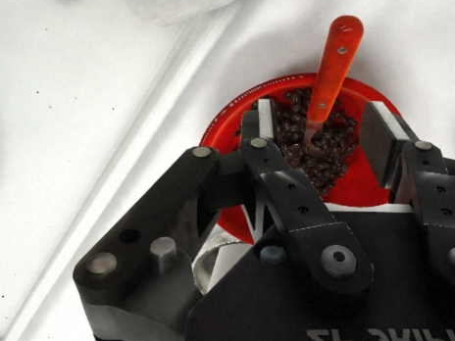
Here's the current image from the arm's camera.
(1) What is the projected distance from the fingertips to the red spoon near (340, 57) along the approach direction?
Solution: 46mm
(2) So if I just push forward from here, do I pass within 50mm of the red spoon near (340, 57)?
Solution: yes
